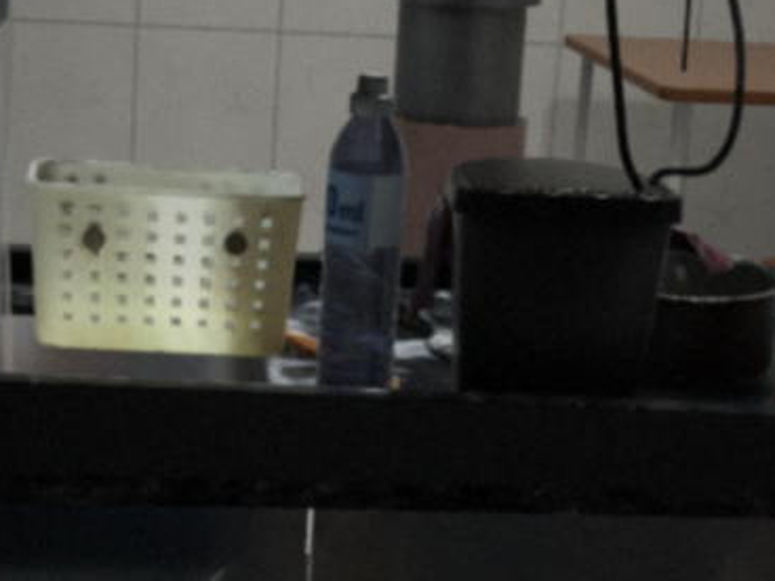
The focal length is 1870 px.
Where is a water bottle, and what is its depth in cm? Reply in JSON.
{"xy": [346, 266], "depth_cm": 124.2}
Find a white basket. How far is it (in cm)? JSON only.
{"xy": [241, 323], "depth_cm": 115.4}
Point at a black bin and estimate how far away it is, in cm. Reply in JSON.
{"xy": [571, 327], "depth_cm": 122.1}
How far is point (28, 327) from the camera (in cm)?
154.0
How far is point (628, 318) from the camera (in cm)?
122.5
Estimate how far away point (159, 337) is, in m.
1.15
